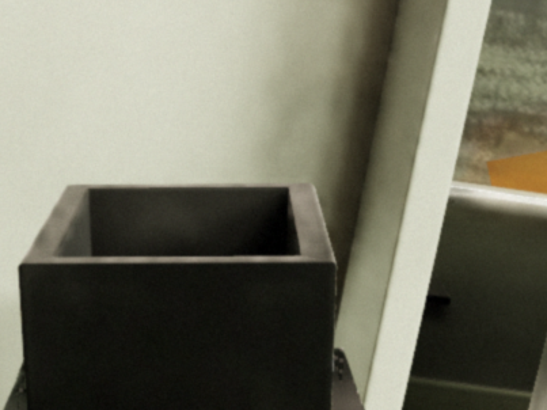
Distance of the spot at (367, 41) from the lens?
=> 30.1 centimeters
The spot at (164, 88) — depth?
=> 30.1 centimeters
Estimate the real-world distance between the spot at (414, 200) and the spot at (164, 88).
=> 8.5 centimeters
Camera distance of the spot at (2, 277)?
=> 31.4 centimeters
What is the distance between the camera and the spot at (109, 281)?
=> 14.6 centimeters
Check which of the spot at (468, 230) and the spot at (414, 200) is farther from the camera.
=> the spot at (468, 230)
From the spot at (2, 277), how far is the spot at (109, 281)?
=> 17.9 centimeters
